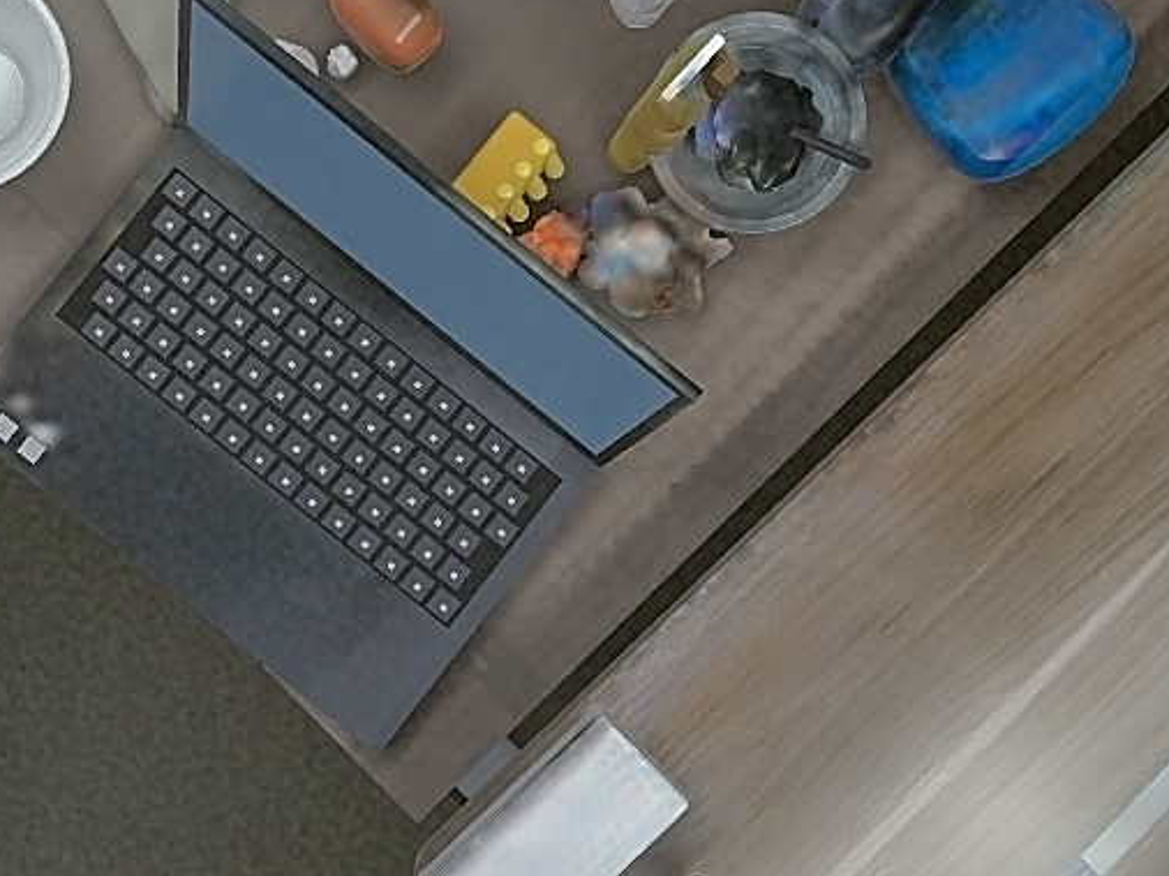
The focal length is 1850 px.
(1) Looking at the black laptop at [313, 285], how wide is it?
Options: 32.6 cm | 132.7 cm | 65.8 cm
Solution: 32.6 cm
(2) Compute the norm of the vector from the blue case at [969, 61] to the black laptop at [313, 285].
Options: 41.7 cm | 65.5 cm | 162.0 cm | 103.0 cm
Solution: 41.7 cm
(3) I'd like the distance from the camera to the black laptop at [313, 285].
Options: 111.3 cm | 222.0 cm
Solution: 111.3 cm
